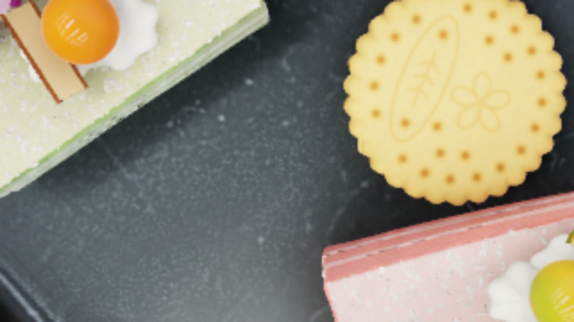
Q: distance between the point at (179, 299) and the pink cake slice at (472, 274), in centimetres? Answer in JSON.
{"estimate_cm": 6.8}
How far do you reckon the round scalloped cookie at (421, 76) is from the point at (249, 219), in centimetres? Answer in JSON.
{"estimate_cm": 4.9}
What's the depth to the point at (179, 299), in centimetres? Answer in JSON.
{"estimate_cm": 22.3}
Measure how far the point at (449, 127) and the point at (490, 190) are from each other. Give it in centimetres. Answer in JSON.
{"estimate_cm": 1.7}
Tell me the distance between the camera and the round scalloped cookie at (421, 76). Give it in centimetres. Answer in JSON.
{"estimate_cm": 21.2}
